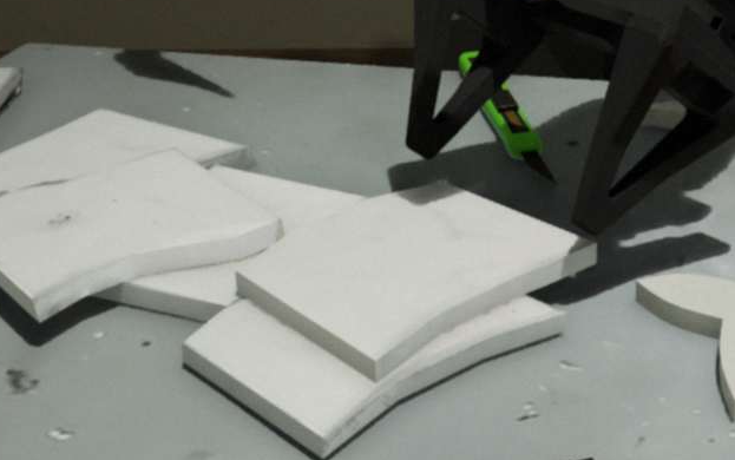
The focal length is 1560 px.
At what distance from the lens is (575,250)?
586 millimetres

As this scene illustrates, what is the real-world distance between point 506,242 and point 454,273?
1.19 inches

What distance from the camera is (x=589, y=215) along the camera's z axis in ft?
1.860

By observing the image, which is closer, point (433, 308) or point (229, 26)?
point (433, 308)

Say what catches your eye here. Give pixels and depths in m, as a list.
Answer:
- curved white foam block [313, 381]: 0.536 m

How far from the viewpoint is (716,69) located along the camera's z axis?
0.553 metres

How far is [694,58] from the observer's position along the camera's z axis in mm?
544

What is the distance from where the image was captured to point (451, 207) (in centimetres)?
62.9

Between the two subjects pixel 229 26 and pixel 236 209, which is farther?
pixel 229 26

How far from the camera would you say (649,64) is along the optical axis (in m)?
0.539

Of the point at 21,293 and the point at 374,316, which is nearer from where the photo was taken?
the point at 374,316

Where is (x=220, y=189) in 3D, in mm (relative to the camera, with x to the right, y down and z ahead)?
(-62, -17, 661)

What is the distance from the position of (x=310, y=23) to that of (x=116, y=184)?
5.659 feet

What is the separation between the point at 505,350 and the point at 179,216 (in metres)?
0.157

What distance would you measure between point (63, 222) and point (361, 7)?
1.737 meters

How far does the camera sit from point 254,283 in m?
0.584

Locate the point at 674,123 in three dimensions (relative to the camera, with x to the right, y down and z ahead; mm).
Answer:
(144, -50, 730)

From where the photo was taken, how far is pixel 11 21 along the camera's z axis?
247.8 centimetres
